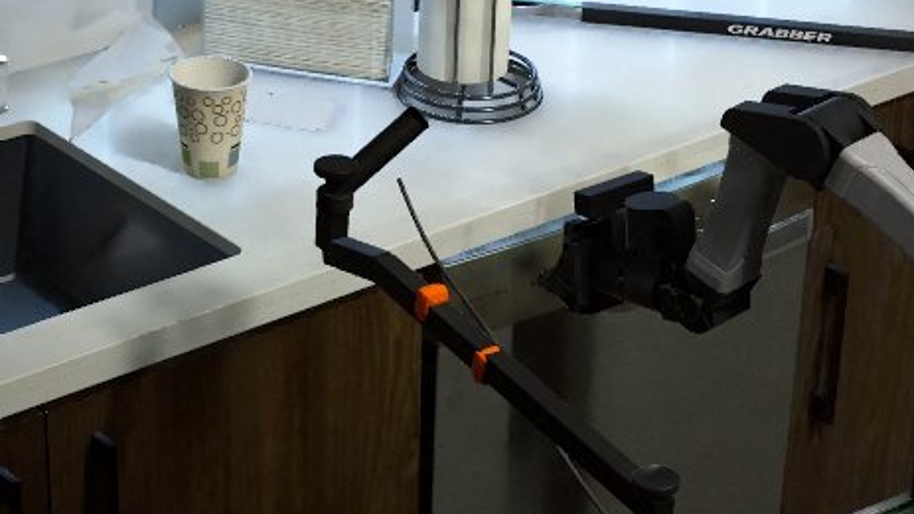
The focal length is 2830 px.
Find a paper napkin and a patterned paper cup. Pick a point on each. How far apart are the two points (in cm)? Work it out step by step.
Paper napkin: at (289, 111), depth: about 320.7 cm
Patterned paper cup: at (210, 143), depth: about 301.6 cm
Offset in the image plane: about 7.6 cm
Depth offset = 320.7 - 301.6 = 19.1 cm
Total distance = sqrt(offset in the image plane^2 + depth offset^2) = sqrt(7.6^2 + 19.1^2) = 20.6 cm
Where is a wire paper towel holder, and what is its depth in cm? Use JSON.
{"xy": [535, 85], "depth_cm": 327.3}
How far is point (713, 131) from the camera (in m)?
3.240
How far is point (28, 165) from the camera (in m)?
3.182
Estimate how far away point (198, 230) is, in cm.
296.2
